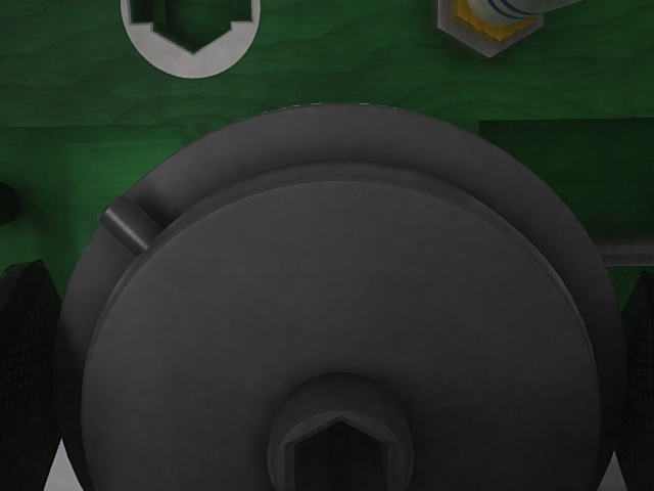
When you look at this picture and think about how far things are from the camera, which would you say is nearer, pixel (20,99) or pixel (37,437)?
Pixel (37,437)
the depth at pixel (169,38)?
Approx. 6.1 in
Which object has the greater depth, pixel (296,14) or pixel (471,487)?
Pixel (296,14)
